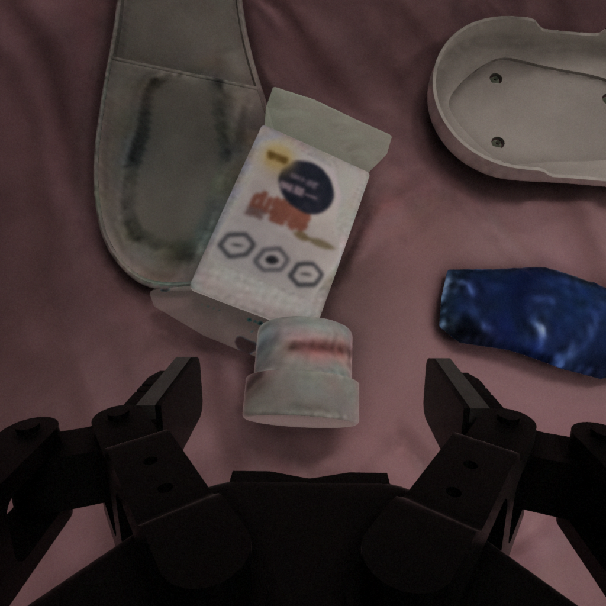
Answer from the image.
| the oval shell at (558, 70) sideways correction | 16.2 cm right |
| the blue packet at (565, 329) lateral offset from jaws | 13.5 cm right |
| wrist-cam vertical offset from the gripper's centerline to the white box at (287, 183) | 6.8 cm up |
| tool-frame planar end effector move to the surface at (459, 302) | 8.1 cm right, then 0.4 cm up |
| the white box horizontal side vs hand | left |
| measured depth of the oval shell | 28.9 cm |
